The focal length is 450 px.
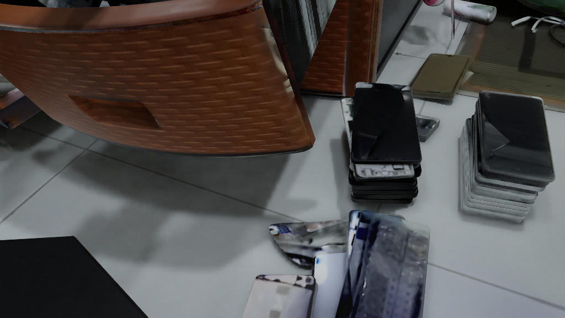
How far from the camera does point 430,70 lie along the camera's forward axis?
2.855 feet

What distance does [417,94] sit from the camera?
0.827m

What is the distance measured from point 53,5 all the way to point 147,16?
308mm

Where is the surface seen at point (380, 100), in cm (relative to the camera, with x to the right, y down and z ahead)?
(14.8, -8.7, 67.8)

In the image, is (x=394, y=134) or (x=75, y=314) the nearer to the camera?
(x=75, y=314)

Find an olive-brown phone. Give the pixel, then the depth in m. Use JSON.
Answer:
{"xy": [446, 77], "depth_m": 0.842}

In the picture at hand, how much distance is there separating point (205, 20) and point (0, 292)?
0.803 feet

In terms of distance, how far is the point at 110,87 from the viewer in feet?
1.542

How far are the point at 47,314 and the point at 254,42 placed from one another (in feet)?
0.831

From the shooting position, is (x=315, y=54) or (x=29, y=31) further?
(x=315, y=54)

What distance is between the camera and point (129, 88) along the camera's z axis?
0.462 metres

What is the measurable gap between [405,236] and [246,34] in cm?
32.1

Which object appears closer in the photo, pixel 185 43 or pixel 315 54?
pixel 185 43

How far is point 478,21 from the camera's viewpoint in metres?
1.025

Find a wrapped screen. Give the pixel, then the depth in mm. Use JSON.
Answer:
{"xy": [380, 240], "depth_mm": 547}

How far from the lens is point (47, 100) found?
22.52 inches

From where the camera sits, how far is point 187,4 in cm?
37.3

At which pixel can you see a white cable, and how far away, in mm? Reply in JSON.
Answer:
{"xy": [526, 17], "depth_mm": 993}

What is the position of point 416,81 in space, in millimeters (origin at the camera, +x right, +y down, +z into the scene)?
(251, -146, 849)

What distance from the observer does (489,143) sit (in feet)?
1.936
